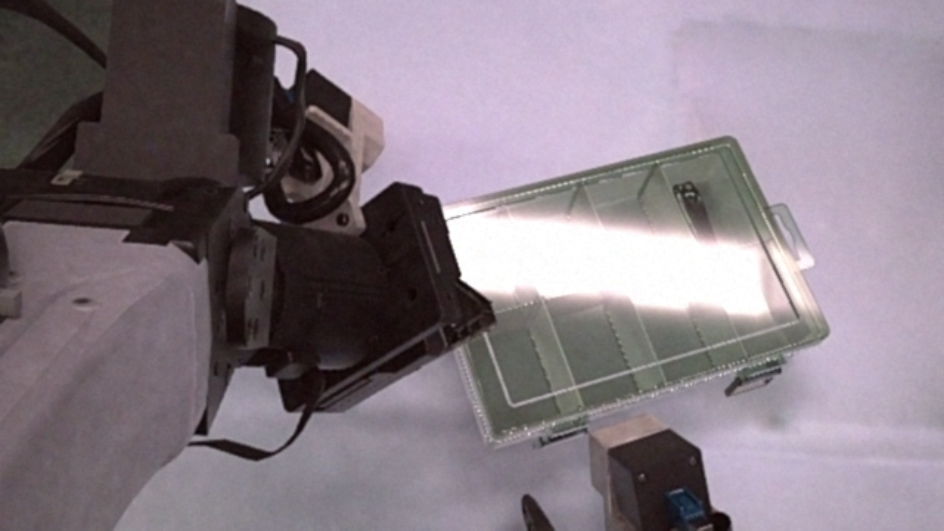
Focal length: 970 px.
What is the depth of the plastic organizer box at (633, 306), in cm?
54.6
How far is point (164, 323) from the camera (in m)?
0.210
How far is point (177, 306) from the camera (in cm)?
21.6
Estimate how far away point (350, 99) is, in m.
0.458
